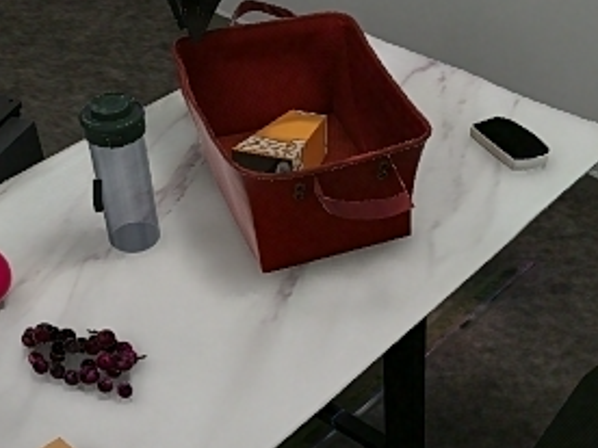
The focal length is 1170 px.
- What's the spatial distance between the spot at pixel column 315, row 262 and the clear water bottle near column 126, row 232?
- The distance is about 0.8 ft.
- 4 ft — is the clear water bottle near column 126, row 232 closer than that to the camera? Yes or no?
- No.
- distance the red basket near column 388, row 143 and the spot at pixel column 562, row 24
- Approximately 4.0 ft.
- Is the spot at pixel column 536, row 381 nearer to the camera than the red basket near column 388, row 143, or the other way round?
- The red basket near column 388, row 143 is closer to the camera.
